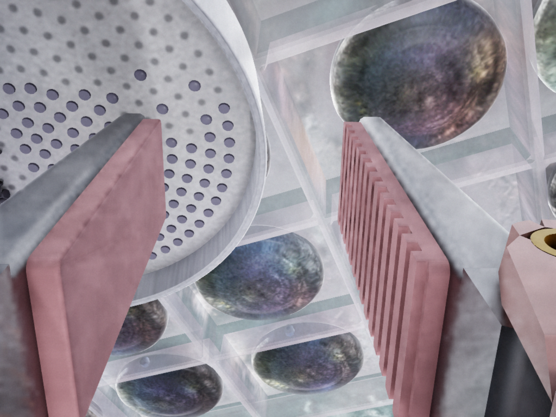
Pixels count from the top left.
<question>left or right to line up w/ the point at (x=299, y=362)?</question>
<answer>right</answer>
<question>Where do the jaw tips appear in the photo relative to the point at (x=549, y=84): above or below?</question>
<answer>below</answer>
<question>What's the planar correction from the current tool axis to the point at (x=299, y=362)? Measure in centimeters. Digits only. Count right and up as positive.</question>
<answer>[1.5, -10.9]</answer>
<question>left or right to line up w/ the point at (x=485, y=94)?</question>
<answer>right</answer>
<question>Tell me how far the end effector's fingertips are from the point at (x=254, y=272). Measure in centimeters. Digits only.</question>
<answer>9.4</answer>
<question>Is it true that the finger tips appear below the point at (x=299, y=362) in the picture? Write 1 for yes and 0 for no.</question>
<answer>0</answer>
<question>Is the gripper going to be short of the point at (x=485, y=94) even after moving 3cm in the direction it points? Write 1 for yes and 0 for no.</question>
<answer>1</answer>
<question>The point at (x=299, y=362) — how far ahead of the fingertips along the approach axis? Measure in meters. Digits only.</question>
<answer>0.090</answer>
